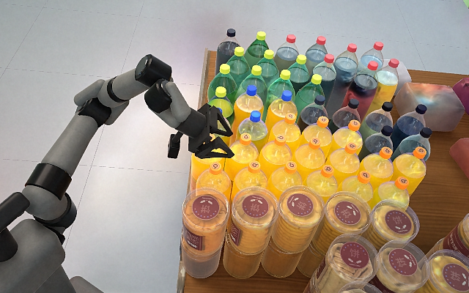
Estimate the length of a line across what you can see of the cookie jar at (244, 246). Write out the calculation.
Actual span ≈ 10.7 cm
Edge pixels: (225, 241), (263, 252)
Span in pixels = √((263 - 225)² + (252 - 241)²) = 40 px
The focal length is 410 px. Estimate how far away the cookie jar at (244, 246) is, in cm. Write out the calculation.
Distance = focal length × actual span / span in pixels = 410 × 10.7 / 40 = 109.7 cm
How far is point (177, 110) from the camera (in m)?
0.84
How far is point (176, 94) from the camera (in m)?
0.84
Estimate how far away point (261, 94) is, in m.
1.33
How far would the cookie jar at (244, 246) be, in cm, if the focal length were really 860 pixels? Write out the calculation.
Distance = focal length × actual span / span in pixels = 860 × 10.7 / 40 = 230.1 cm
